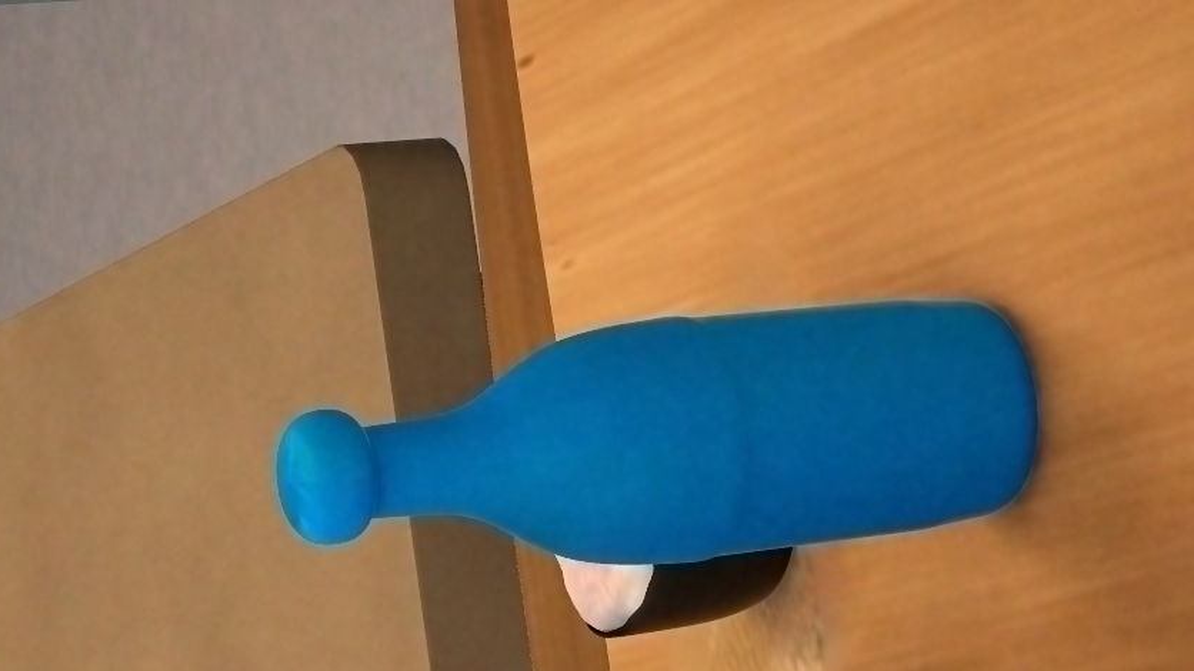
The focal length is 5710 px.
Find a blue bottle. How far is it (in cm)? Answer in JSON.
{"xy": [844, 454], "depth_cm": 76.9}
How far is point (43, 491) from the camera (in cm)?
122.5
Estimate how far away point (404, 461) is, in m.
0.753
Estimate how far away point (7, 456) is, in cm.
124.4
